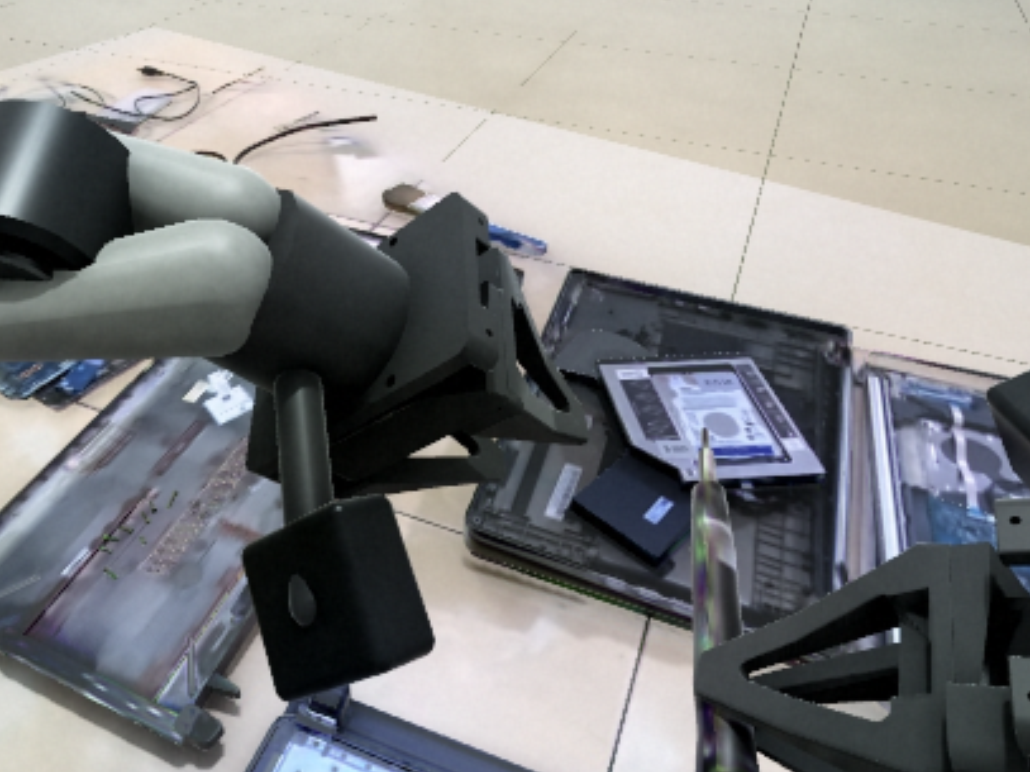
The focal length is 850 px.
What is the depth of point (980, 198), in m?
1.034
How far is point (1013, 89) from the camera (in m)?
1.348
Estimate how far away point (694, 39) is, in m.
1.589
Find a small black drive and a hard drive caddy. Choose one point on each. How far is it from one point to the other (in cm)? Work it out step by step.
Small black drive: at (649, 532), depth ≈ 55.7 cm
Hard drive caddy: at (661, 408), depth ≈ 63.9 cm
Difference in the image plane ≈ 7.9 cm
Depth difference = 63.9 - 55.7 = 8.2 cm
Straight-line distance = √(difference in the image plane² + depth difference²) = √(7.9² + 8.2²) = 11.4 cm
